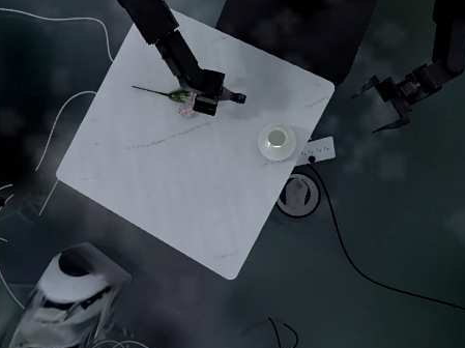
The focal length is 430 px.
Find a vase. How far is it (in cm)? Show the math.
Pixel: (279, 138)
Edge pixels: (264, 129), (289, 155)
Apparent span = √((289 - 264)² + (155 - 129)²) = 36 px
Real span ≈ 10.8 cm
Depth = focal length · real span / apparent span = 430 · 10.8 / 36 = 129.0 cm
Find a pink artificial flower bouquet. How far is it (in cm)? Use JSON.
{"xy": [182, 110], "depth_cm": 142.1}
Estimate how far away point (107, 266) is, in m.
2.063
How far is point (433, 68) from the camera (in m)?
1.073
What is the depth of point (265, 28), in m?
1.884
